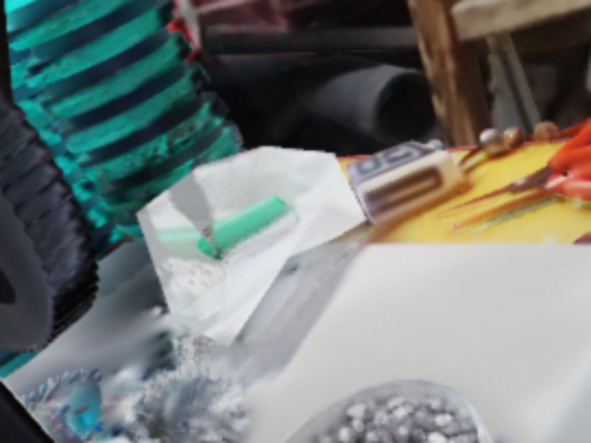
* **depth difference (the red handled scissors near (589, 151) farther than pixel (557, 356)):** 97 millimetres
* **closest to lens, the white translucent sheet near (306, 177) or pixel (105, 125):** the white translucent sheet near (306, 177)
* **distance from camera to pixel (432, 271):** 238 millimetres
